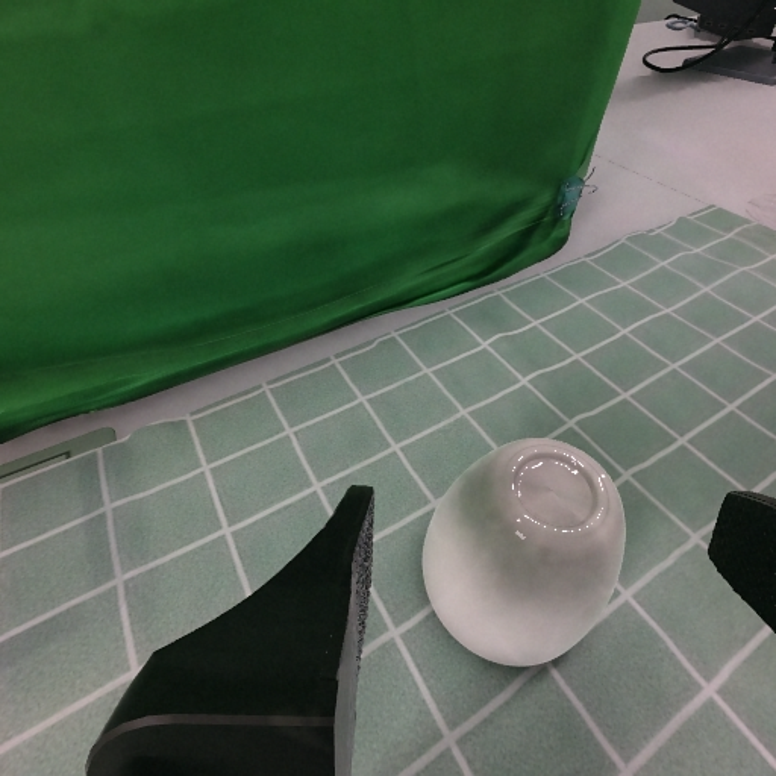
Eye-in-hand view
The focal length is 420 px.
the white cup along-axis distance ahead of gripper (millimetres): 9
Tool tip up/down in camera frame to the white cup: down
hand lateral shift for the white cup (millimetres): 6 to the left
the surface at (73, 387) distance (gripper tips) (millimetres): 233
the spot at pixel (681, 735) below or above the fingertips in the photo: below
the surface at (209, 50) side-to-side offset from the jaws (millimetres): 118 to the left
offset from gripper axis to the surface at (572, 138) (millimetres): 95 to the right / 148 up
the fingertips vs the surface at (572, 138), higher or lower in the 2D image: lower
